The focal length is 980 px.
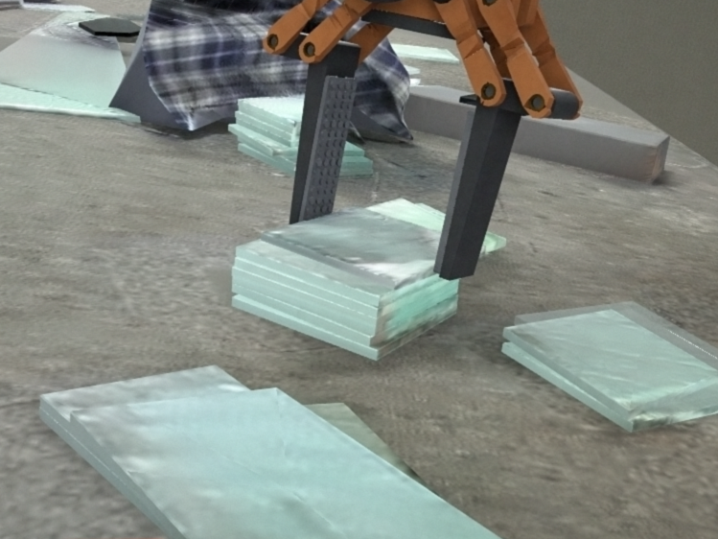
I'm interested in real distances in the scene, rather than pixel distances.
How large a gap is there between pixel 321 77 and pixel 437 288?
0.317ft

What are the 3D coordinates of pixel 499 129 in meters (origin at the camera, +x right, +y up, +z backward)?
(0.052, 0.051, -0.355)

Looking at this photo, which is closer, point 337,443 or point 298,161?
point 337,443

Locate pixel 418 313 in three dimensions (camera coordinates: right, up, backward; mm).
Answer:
(23, -17, -385)

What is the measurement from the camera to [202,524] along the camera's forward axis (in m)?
0.237

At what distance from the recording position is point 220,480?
25.4 centimetres

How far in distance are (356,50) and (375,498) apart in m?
0.211

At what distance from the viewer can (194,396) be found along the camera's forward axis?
0.299 m

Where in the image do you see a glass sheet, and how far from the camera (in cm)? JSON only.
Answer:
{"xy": [28, 67], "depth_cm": 76.7}

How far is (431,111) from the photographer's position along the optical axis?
2.338 feet

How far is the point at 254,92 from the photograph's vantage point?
0.650 m

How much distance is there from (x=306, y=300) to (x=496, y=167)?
88 millimetres

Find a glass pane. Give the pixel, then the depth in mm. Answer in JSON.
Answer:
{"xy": [264, 143], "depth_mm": 589}

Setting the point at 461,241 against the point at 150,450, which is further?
the point at 461,241

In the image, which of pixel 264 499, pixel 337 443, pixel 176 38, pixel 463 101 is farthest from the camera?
pixel 463 101

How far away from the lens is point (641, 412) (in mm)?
336

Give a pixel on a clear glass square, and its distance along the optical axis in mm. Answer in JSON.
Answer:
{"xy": [677, 365], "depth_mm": 355}

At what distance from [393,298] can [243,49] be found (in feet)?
1.068

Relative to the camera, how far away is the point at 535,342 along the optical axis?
37.3 cm

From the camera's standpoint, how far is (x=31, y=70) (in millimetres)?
758
